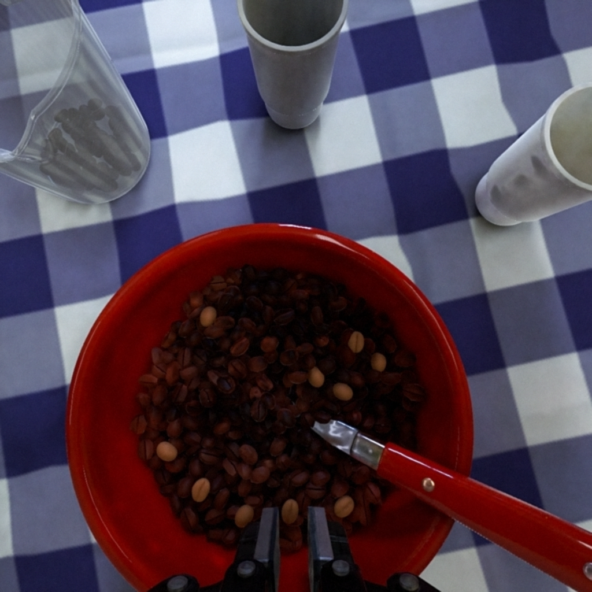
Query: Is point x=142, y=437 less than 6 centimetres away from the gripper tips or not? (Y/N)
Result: N
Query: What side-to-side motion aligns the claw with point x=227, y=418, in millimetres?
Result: Left by 32 millimetres
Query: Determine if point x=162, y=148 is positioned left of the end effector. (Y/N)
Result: Y
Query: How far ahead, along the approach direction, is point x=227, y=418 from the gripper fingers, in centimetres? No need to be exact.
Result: 2 centimetres
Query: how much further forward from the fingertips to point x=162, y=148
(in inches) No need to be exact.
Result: 2 inches
